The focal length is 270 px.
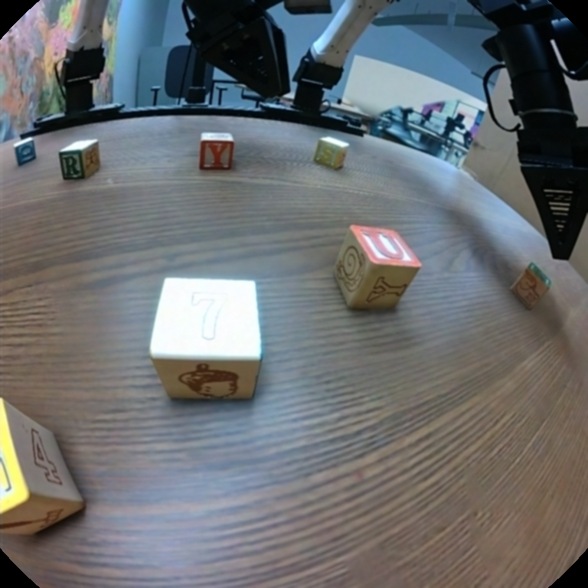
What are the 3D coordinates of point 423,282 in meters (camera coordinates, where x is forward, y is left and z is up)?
(0.163, -0.086, 0.007)

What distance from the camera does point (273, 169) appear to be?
249mm

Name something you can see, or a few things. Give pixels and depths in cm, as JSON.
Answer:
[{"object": "alphabet block", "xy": [329, 147], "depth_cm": 27.7}]

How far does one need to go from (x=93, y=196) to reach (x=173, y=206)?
0.076 m

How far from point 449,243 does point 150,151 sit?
329mm

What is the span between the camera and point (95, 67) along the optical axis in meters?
0.272

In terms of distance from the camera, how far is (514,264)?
24.5cm

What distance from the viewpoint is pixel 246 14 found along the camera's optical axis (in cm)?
14.2

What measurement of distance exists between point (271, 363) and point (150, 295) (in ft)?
0.208

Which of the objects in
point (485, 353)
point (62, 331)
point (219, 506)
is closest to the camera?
point (219, 506)

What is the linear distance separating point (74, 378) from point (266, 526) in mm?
85

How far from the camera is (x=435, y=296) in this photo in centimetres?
15.6

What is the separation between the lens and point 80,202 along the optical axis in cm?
15.2

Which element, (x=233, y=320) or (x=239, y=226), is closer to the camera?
(x=233, y=320)

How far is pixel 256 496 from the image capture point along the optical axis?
6.5 centimetres

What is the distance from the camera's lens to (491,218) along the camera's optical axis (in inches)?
14.27

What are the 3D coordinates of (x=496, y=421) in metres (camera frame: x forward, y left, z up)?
(0.097, -0.102, -0.064)

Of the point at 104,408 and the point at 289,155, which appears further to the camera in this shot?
the point at 289,155
